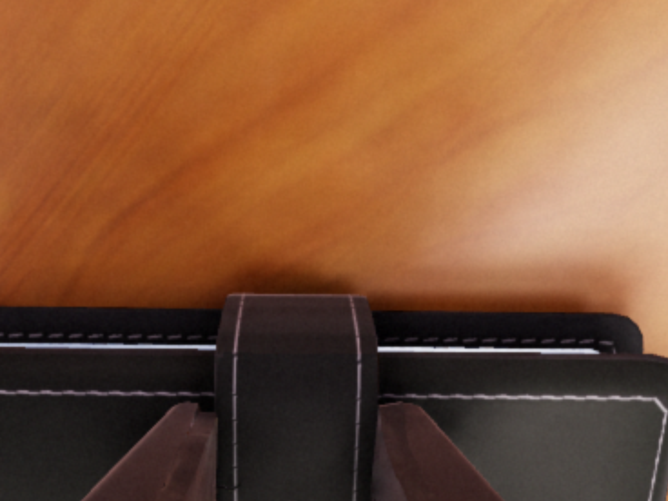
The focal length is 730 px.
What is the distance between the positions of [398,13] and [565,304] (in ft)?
0.166

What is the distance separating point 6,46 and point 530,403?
0.278 ft

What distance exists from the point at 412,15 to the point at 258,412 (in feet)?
0.183

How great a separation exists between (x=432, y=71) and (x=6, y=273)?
6.9 cm

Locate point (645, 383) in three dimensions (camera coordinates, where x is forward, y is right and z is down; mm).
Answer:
(99, 41, 17)

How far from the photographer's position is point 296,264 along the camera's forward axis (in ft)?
0.357

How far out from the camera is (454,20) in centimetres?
9.8

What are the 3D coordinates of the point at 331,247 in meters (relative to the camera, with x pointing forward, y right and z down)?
(0.108, -0.001, -0.001)

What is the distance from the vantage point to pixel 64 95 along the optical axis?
0.098m

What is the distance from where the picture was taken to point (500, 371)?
0.323 feet

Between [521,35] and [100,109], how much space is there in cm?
5.9

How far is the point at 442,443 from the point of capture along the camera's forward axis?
8.2 centimetres

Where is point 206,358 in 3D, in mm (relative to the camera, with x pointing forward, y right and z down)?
(97, -17, 14)

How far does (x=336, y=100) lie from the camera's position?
0.101 meters

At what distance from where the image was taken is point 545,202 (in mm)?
108

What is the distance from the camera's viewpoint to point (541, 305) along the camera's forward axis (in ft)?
0.372

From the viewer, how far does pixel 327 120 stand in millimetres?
102

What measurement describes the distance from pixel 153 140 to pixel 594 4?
6.3cm
